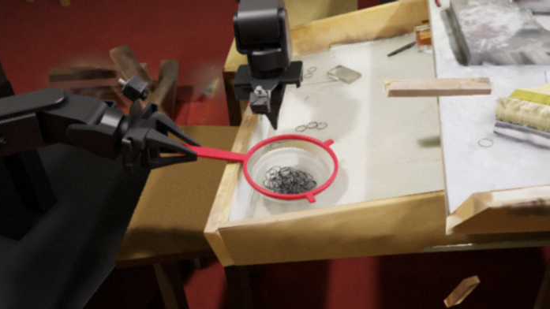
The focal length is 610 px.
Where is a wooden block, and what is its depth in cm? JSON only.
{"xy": [421, 85], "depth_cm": 82.9}
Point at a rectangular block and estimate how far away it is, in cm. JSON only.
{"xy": [351, 75], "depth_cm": 112.9}
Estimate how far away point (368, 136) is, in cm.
96.4
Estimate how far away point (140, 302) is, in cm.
147.0
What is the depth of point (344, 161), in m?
0.927
